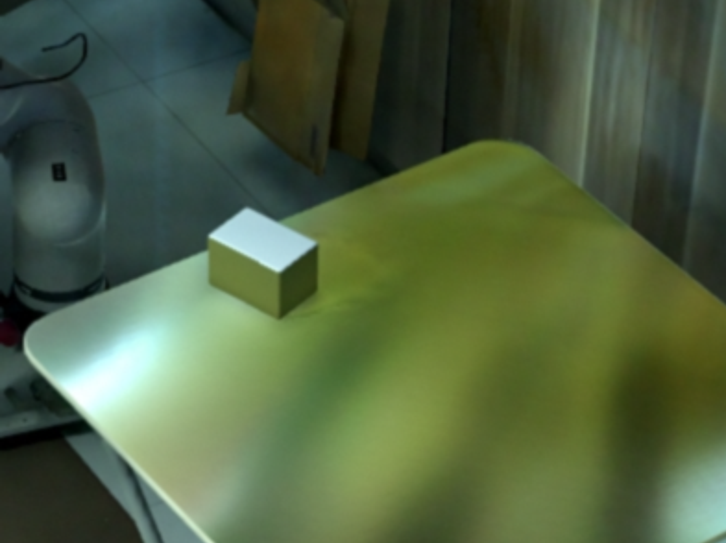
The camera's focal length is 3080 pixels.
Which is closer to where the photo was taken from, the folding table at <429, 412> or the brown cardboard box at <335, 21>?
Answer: folding table
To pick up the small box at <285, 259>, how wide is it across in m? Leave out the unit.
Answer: 0.09
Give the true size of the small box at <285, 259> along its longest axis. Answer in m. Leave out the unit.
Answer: 0.13
